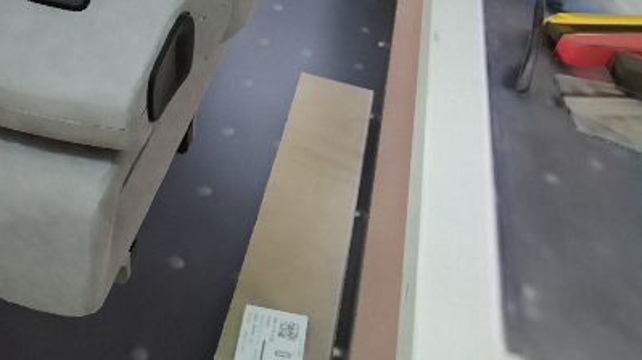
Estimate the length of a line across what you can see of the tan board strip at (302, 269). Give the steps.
Actual size ≈ 7.0 cm
Endpoints: (246, 253), (343, 282)
Size in pixels = √((343 − 246)² + (282 − 253)²) = 101 px
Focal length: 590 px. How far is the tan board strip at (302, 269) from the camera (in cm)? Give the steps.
Depth = focal length × actual size / size in pixels = 590 × 7.0 / 101 = 40.9 cm
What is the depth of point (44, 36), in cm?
14.9
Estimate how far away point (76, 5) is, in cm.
15.3
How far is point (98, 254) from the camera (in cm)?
17.9
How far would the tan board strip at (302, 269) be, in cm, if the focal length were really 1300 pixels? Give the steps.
Depth = focal length × actual size / size in pixels = 1300 × 7.0 / 101 = 90.1 cm
